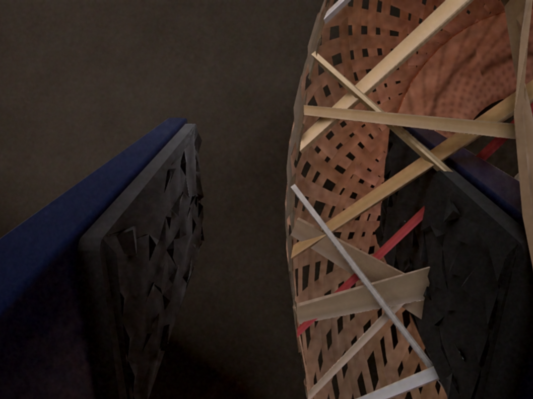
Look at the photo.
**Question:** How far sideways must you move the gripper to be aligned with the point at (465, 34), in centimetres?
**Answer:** Around 6.4 cm to the right.

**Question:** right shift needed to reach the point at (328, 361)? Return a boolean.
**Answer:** True

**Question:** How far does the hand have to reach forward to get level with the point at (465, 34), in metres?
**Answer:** That'd be 0.084 m.

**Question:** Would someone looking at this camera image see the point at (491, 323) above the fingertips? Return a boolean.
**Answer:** False.

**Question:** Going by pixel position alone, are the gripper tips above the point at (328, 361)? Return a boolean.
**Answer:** True.

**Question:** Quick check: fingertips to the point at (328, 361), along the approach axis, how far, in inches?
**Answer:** Approximately 0.3 in.

